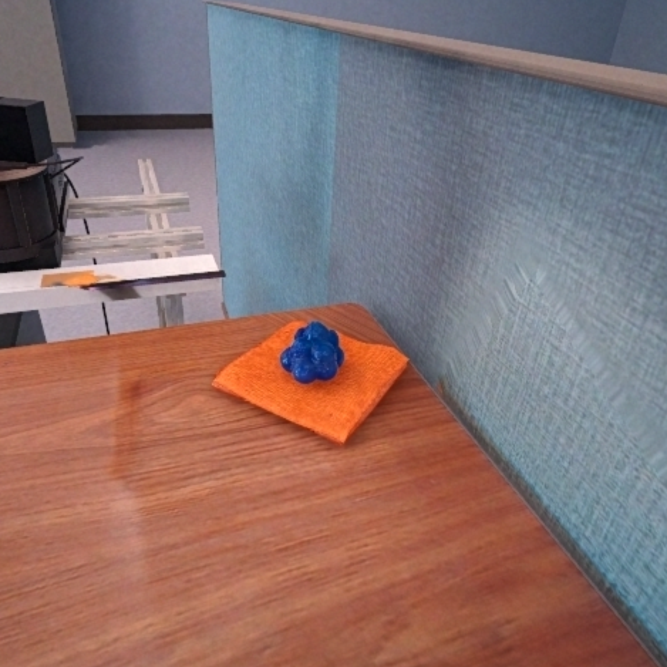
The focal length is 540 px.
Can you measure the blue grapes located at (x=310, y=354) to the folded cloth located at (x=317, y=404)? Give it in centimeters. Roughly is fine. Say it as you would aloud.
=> four centimetres
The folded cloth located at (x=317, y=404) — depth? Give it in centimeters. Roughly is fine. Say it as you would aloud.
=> thirty-seven centimetres
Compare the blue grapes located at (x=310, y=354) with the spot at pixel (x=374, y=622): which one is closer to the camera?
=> the spot at pixel (x=374, y=622)
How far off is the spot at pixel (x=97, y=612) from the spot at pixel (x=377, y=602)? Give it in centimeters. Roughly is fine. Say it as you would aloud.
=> thirteen centimetres
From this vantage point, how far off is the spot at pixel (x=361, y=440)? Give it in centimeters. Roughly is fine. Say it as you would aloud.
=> thirty-five centimetres
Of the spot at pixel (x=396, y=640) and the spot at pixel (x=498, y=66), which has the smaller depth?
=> the spot at pixel (x=396, y=640)
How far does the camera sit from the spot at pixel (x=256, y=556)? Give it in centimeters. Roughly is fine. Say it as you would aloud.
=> twenty-eight centimetres
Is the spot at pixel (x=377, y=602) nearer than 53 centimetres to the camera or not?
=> yep
